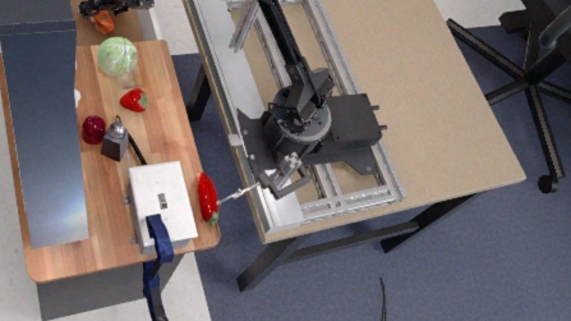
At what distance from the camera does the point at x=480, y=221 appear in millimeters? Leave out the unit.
1800
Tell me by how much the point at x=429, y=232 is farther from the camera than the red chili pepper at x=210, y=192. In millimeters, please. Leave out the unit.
773
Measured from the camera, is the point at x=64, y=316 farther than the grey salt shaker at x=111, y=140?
Yes
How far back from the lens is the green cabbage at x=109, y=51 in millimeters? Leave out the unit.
976
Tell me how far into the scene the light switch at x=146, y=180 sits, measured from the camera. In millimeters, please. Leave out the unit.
895
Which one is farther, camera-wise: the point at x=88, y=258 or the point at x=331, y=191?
point at x=331, y=191
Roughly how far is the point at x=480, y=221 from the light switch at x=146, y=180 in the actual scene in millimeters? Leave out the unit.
1192
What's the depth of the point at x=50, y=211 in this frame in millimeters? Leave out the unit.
754
